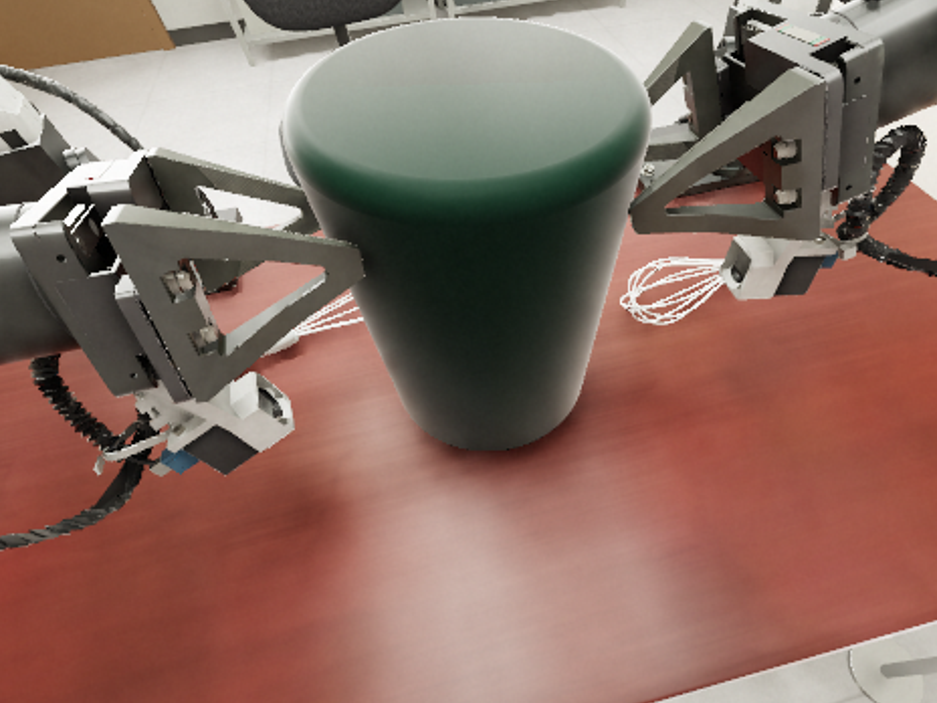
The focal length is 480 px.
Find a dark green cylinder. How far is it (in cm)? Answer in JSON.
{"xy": [507, 227], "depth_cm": 17.3}
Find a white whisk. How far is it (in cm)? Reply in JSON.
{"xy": [285, 344], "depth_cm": 39.8}
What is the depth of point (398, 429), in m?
0.36
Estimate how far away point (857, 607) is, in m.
0.28
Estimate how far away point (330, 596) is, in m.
0.30
